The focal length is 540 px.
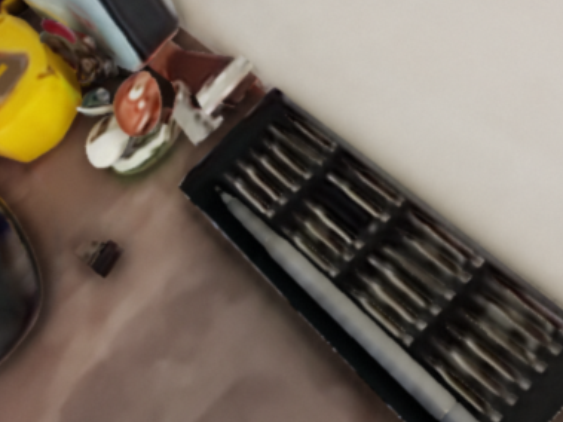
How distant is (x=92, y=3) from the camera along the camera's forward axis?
23.6 cm

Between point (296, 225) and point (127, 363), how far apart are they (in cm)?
9.1

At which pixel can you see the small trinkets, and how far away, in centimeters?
(137, 127), 24.2 centimeters

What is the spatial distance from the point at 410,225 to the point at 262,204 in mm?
58

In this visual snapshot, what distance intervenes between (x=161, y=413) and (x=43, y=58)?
0.174 metres

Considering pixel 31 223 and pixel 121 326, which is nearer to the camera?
pixel 121 326

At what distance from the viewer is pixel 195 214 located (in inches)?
9.56

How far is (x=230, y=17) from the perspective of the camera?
220mm

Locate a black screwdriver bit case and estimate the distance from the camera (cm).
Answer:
(529,349), 18.1 cm

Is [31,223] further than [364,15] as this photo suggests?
Yes

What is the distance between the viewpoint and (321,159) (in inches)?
8.74

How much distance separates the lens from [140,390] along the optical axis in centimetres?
21.6

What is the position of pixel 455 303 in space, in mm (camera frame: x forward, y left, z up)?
(191, -60, -32)

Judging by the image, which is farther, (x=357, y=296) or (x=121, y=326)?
(x=121, y=326)

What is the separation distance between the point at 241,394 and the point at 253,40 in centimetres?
14.0

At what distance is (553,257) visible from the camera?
0.165m

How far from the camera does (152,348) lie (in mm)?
222

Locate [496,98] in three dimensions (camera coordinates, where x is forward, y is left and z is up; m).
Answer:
(0.127, -0.049, 0.026)

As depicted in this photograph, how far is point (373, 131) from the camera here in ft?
0.644
